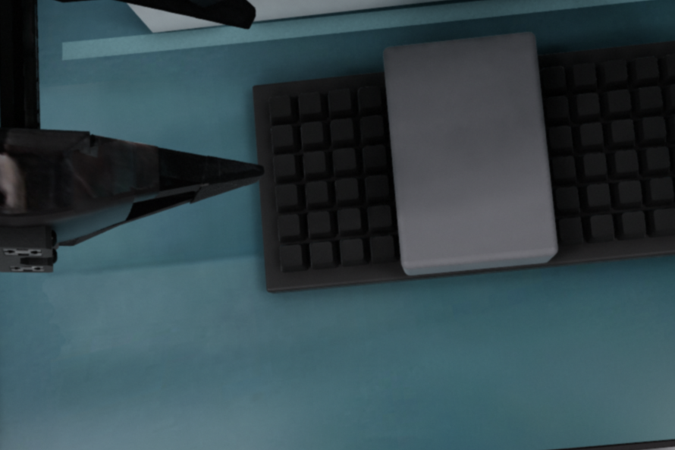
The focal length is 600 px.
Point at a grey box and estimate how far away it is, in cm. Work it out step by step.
Pixel: (455, 103)
Endpoints: (456, 39), (480, 268)
Size in the image = sqrt((480 - 456)^2 + (268 - 39)^2) = 230 px
Real size: about 13.2 cm
Depth = focal length * real size / size in the image = 600 * 13.2 / 230 = 34.4 cm
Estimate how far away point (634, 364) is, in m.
0.38
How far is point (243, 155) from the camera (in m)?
0.40
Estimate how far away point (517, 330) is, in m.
0.38
